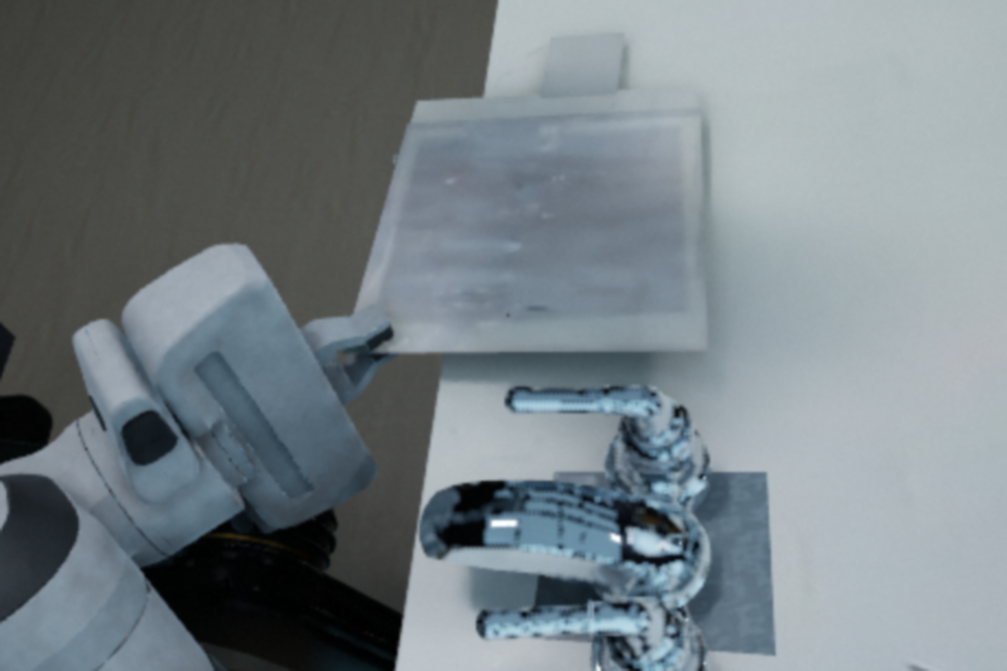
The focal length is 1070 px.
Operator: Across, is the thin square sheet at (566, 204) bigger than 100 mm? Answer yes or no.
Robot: yes
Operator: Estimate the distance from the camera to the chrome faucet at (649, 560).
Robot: about 495 mm
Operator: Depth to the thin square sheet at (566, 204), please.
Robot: about 646 mm
